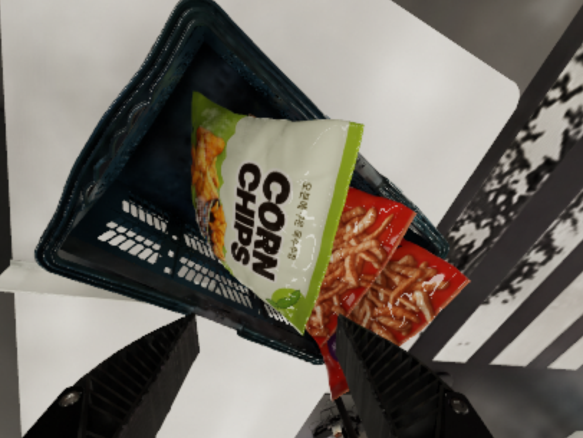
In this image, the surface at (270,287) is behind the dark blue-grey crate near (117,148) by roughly 6cm.
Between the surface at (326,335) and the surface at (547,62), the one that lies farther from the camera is the surface at (547,62).
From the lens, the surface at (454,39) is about 111cm away.
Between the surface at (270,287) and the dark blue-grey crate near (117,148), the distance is 15cm.
